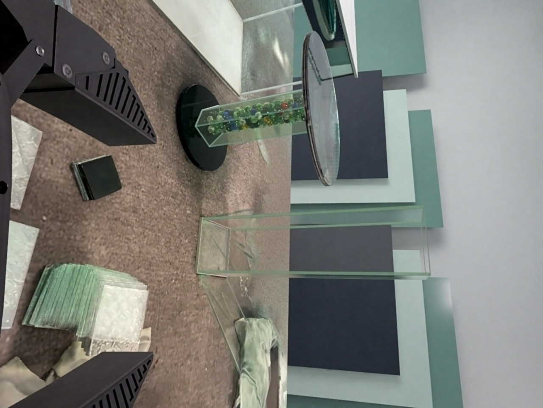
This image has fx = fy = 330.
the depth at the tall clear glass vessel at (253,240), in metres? 0.620 metres.
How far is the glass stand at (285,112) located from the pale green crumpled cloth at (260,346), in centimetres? 56.4 centimetres.
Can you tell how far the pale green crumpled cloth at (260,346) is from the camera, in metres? 0.815 metres.
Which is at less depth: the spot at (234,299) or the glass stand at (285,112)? The glass stand at (285,112).
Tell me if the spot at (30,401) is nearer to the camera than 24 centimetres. Yes.
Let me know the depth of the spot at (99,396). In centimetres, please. 12.3 centimetres.
